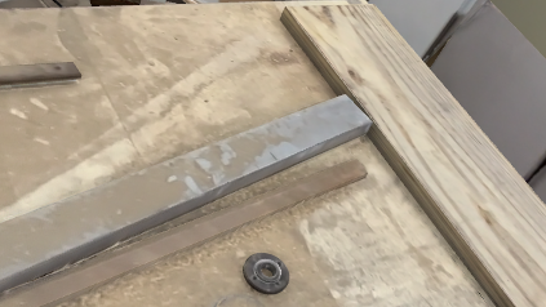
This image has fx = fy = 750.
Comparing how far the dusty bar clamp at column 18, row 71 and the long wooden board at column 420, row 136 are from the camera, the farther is the long wooden board.
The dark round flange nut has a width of 4.1 centimetres.
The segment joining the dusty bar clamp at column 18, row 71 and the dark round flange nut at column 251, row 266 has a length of 27.5 centimetres.
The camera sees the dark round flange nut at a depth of 63.3 centimetres.
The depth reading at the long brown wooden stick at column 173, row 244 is 61.2 centimetres.
